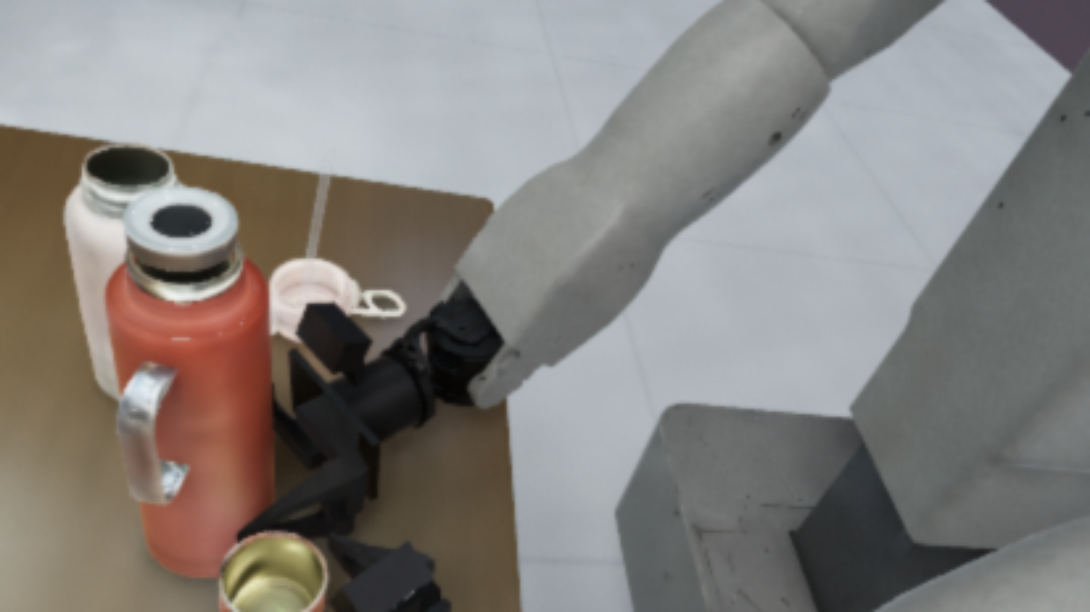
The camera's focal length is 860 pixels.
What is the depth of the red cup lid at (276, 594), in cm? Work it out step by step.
Real size ~ 6.3 cm
Endpoints: (219, 594), (323, 594)
Apparent size = 323 - 219 = 104 px
Distance from the camera = focal length * real size / apparent size = 860 * 6.3 / 104 = 52.1 cm
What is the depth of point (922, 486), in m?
0.735
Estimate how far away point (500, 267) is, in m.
0.621
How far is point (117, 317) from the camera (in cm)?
41.5
